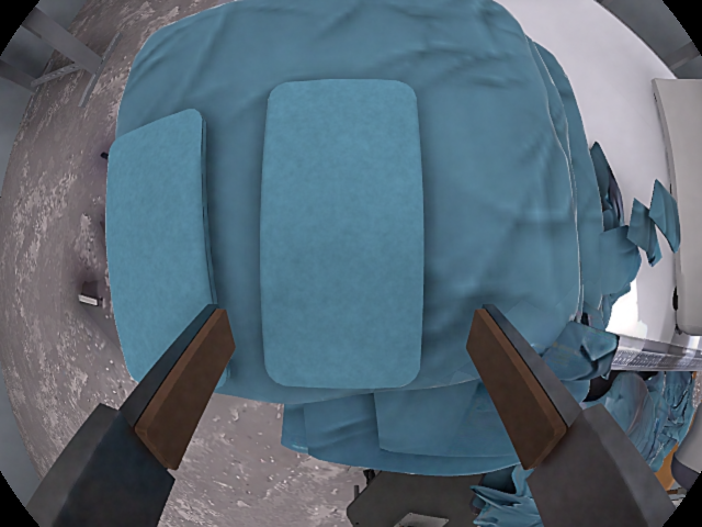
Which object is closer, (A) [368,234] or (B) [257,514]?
(A) [368,234]

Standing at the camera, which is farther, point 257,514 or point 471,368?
point 257,514

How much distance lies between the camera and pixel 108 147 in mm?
904

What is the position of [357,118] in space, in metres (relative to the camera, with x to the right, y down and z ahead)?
(0.002, -0.053, 0.093)

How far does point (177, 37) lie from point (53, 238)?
1740 millimetres

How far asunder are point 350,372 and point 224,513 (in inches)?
66.16

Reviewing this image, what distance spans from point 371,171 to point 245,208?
1.97 inches

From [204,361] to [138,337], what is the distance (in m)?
0.065

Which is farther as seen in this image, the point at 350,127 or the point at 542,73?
the point at 542,73

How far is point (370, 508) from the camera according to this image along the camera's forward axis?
62.4 cm

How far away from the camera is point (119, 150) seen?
9.3cm

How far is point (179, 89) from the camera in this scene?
10.0 cm

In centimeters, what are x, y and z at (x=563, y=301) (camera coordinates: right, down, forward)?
(10.0, 1.8, 10.5)

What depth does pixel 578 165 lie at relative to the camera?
0.143 metres

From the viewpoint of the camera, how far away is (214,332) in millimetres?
68

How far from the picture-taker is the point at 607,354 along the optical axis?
0.104m

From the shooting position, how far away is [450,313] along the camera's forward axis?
0.104m

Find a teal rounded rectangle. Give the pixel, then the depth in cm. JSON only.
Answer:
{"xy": [329, 209], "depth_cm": 9.4}
